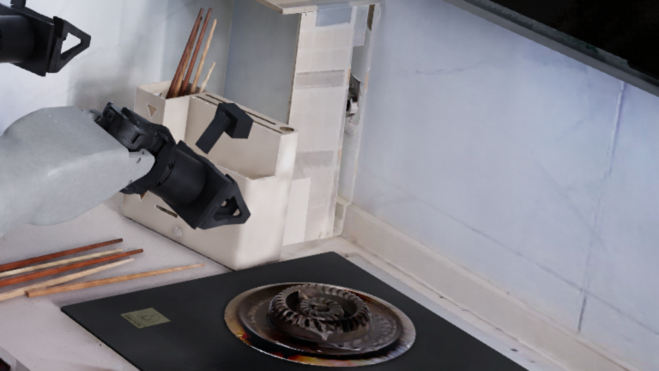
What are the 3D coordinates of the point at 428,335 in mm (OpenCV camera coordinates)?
(117, 176, 2552)

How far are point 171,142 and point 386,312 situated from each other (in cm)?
36.9

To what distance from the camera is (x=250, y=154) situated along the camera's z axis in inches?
105.99

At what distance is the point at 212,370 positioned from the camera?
2407 mm

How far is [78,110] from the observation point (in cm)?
232.7

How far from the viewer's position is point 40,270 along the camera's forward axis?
2599 mm

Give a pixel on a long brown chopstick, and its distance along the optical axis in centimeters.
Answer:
(69, 288), 256.9 centimeters

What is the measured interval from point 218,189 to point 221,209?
105 mm

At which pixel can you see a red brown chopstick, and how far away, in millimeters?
[27, 262], 2624 millimeters

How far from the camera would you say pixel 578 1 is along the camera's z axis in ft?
7.592

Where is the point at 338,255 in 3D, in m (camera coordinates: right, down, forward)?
(0.011, 0.089, 2.745)

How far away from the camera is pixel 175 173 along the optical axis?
240.5 centimetres

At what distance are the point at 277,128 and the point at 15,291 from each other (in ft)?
1.270

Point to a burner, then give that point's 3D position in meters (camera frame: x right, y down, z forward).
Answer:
[320,310], at (-0.011, 0.147, 2.550)

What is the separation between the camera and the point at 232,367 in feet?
7.942

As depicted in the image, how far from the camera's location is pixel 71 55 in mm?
2674

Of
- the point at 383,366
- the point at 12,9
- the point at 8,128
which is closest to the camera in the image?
the point at 8,128

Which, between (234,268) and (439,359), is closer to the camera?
(439,359)

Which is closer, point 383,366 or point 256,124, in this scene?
point 383,366

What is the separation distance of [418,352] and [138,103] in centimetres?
51.8
